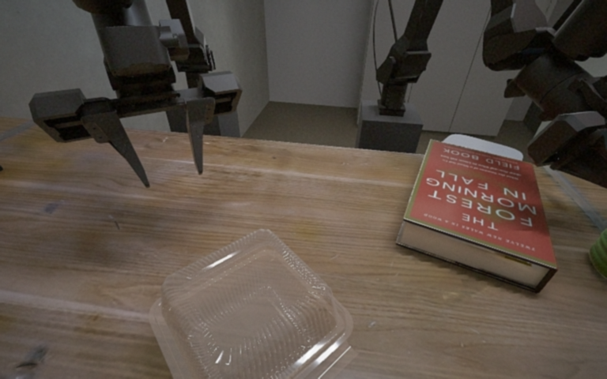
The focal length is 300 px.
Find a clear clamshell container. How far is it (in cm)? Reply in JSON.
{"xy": [192, 324], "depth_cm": 19.7}
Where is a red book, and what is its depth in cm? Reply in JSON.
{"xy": [489, 220], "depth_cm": 35.1}
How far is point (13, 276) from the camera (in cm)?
32.5
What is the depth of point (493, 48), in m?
0.415
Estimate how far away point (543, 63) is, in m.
0.371
